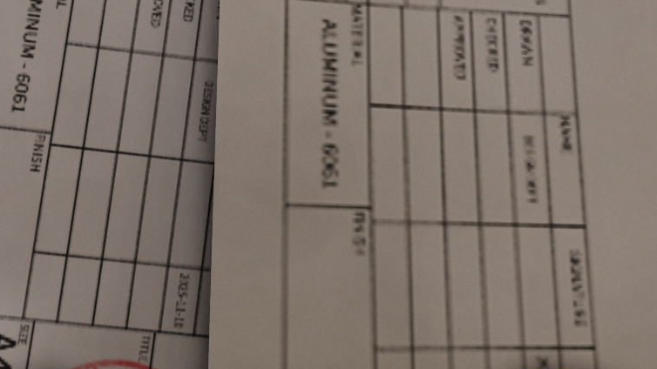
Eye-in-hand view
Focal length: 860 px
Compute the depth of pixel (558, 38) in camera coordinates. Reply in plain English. About 0.115m from the camera.
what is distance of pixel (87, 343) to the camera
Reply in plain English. Depth: 0.105m.
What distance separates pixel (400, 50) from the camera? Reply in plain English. 0.111m from the camera.
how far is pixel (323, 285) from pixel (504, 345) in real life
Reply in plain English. Estimated: 0.023m.
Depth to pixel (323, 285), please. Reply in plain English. Roughly 0.102m from the viewpoint.
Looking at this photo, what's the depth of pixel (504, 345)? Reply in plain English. I'd say 0.104m.
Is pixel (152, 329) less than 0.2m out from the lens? Yes.
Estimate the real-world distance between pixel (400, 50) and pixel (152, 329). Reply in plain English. Around 0.047m, point to point.
